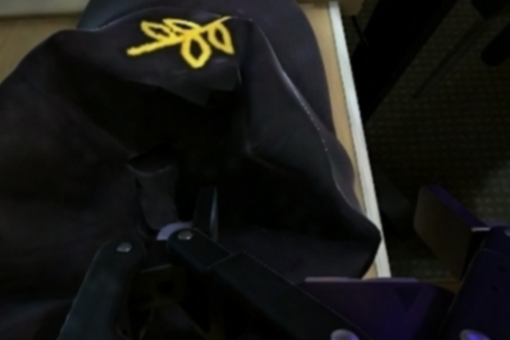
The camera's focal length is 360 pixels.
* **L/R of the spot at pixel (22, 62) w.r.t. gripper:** left
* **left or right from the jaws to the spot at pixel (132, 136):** left
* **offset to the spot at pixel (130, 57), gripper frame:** left by 83 mm, up by 59 mm and forward by 12 mm
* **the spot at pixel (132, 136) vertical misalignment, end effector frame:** up by 20 mm
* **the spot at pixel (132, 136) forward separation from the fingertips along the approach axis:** 19 mm
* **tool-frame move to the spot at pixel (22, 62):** left by 130 mm, up by 57 mm and forward by 7 mm
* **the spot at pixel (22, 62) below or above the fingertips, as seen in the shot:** above
